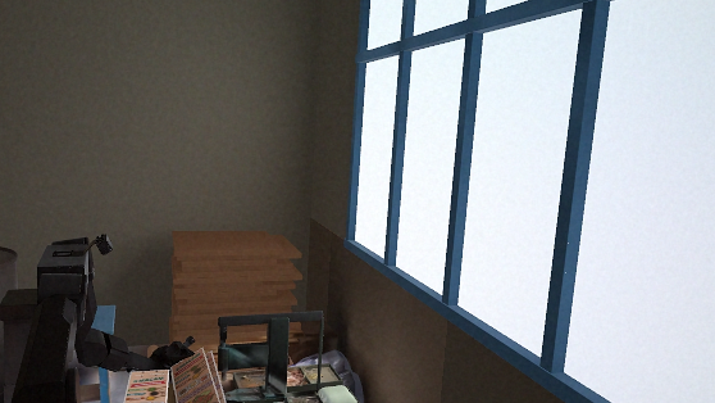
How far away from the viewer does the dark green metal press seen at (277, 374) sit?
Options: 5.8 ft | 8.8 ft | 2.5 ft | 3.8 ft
5.8 ft

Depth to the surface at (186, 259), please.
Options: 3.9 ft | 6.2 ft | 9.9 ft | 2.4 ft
9.9 ft

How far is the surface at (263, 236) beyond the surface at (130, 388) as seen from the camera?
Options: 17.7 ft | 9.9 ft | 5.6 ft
5.6 ft

